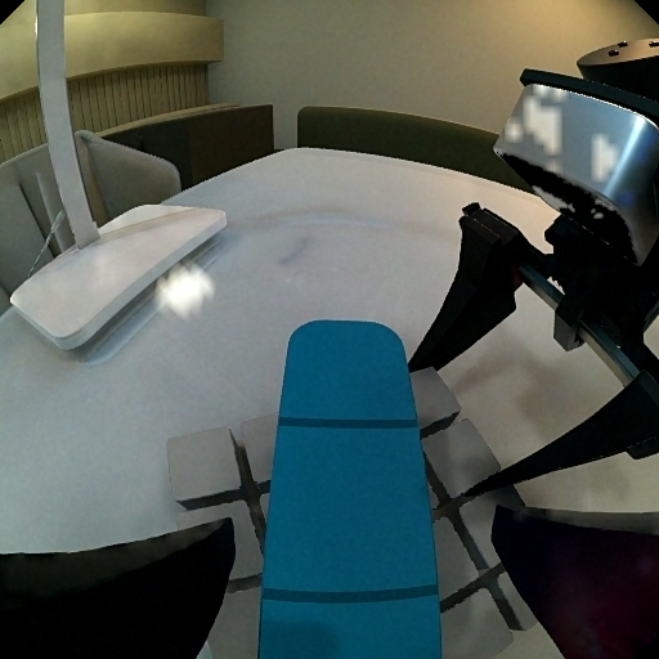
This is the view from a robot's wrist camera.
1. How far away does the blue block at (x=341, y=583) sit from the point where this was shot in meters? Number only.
0.036
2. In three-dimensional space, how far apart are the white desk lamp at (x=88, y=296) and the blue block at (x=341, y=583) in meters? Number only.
0.250
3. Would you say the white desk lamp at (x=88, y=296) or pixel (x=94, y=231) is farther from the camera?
pixel (x=94, y=231)
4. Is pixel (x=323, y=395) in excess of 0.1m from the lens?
No
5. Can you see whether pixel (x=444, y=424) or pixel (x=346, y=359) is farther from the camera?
pixel (x=444, y=424)
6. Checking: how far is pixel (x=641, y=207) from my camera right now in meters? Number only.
0.035
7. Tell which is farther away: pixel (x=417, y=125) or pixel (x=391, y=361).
pixel (x=417, y=125)
